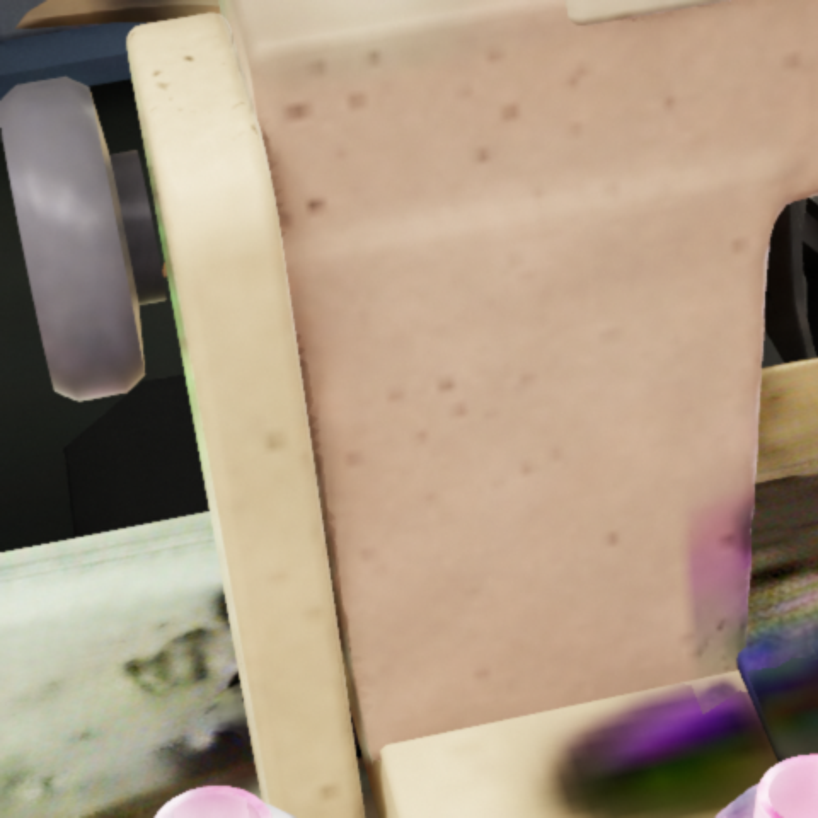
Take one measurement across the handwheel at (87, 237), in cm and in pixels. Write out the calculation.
True size ≈ 9.0 cm
Edge pixels: (56, 78), (119, 393)
Size in pixels = sqrt((119 - 56)^2 + (393 - 78)^2) = 321 px
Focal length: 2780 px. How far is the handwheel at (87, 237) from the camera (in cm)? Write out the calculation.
Depth = focal length * true size / size in pixels = 2780 * 9.0 / 321 = 77.9 cm
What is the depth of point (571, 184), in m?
0.789
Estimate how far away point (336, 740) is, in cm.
87.6
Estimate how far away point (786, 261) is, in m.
1.019
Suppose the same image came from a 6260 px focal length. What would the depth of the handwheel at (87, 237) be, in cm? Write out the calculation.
Depth = focal length * true size / size in pixels = 6260 * 9.0 / 321 = 175.5 cm
